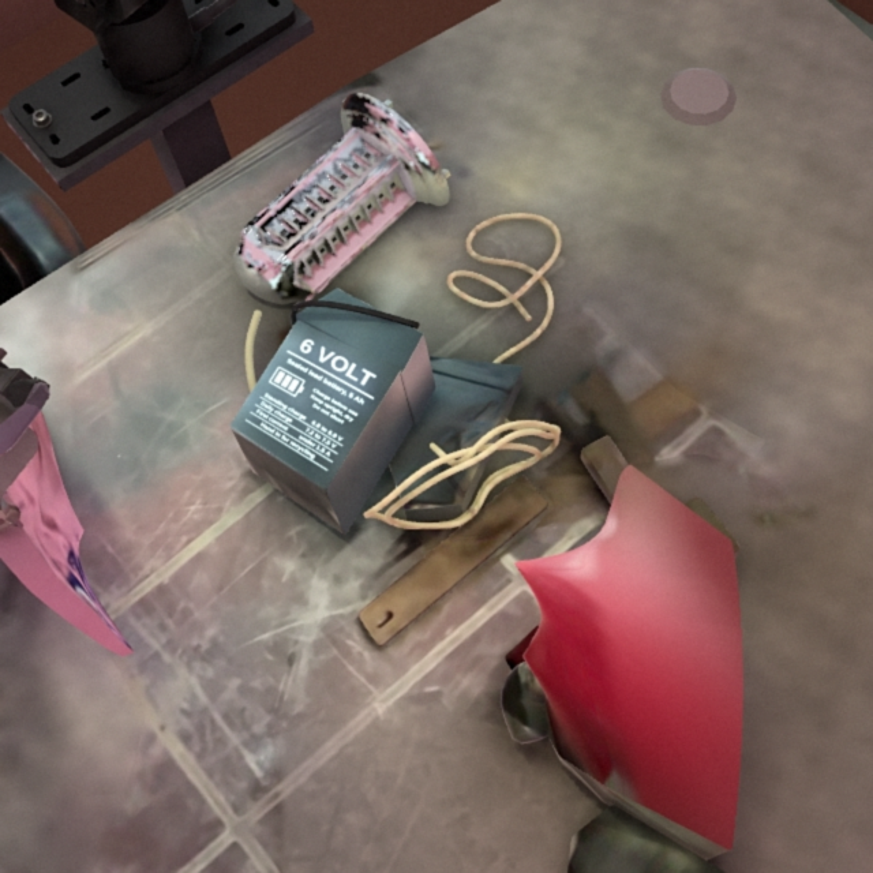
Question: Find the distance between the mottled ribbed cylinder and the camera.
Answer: Approx. 71.2 centimeters

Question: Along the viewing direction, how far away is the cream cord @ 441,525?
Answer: Approx. 65.3 centimeters

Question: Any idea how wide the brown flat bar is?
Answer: Approx. 2.4 centimeters

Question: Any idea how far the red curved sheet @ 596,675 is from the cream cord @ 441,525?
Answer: Approx. 15.6 centimeters

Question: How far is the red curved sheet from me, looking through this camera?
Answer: Approx. 52.7 centimeters

